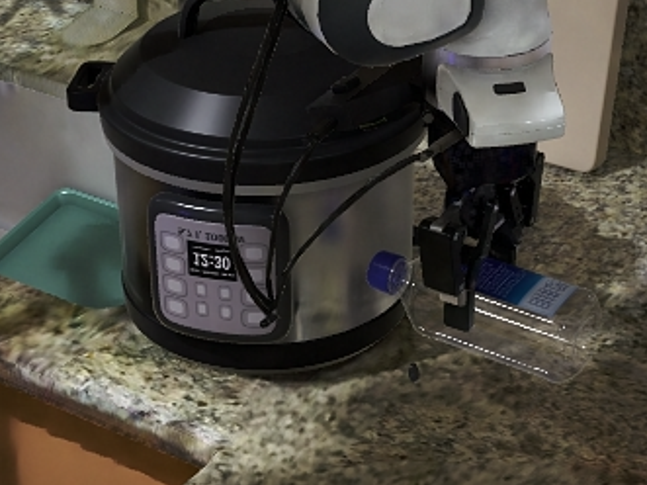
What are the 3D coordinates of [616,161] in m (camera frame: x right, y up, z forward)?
(0.293, 0.081, 1.739)

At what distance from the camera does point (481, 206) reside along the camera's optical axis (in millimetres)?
1222

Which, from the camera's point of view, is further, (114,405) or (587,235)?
(587,235)

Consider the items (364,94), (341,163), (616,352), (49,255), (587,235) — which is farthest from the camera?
(49,255)

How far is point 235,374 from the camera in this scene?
1.42 metres

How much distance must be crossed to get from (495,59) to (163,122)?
299mm

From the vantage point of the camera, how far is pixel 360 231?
1369mm

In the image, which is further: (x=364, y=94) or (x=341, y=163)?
(x=341, y=163)

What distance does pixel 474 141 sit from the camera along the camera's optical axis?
1122 millimetres

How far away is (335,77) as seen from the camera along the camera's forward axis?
133.4cm

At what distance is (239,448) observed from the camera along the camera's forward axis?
1332 millimetres

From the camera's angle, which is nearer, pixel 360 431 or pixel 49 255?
pixel 360 431

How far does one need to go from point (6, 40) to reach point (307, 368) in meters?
0.78

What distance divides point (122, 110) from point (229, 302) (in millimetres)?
172

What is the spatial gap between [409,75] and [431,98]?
42 millimetres

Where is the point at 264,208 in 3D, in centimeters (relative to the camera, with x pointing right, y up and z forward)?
(-4.4, 2.6, 131.9)

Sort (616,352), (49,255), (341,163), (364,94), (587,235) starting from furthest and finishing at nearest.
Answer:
1. (49,255)
2. (587,235)
3. (616,352)
4. (341,163)
5. (364,94)

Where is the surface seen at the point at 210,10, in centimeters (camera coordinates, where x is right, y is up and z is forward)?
(-9.4, 19.1, 144.1)

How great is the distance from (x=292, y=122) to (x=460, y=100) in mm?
206

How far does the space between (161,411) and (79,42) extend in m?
0.75

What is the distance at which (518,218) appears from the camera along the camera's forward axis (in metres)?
1.27

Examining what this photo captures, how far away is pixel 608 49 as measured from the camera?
5.422ft

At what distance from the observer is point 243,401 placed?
138.6cm
